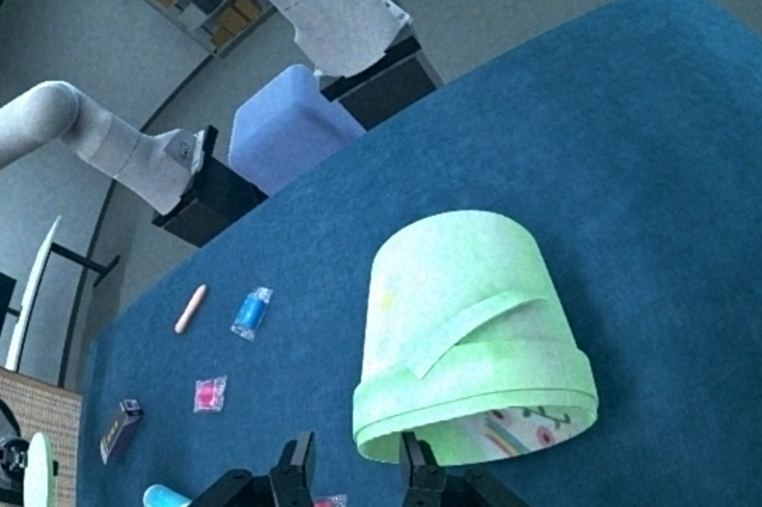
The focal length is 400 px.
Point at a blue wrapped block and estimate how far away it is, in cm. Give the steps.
Position in the image: (247, 322)
Endpoints: (241, 335), (262, 287)
Size in pixels = sqrt((262 - 241)^2 + (335 - 287)^2) = 52 px
Physical size ≈ 6.7 cm
Depth = focal length * physical size / size in pixels = 400 * 6.7 / 52 = 51.5 cm
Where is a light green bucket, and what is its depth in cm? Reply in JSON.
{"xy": [460, 335], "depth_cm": 16.8}
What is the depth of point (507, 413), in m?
0.260
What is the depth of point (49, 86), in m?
0.471
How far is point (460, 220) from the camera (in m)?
0.222
